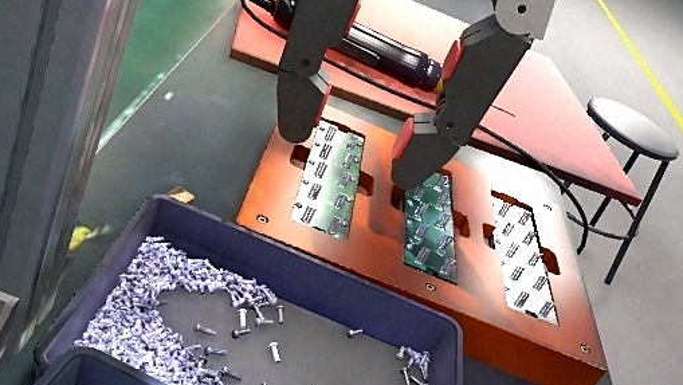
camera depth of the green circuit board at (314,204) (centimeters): 52
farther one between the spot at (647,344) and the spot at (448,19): spot at (647,344)
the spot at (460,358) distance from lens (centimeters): 44
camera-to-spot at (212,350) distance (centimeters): 41
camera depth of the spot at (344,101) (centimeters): 75
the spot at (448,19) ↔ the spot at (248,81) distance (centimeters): 51
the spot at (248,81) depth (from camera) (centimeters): 70
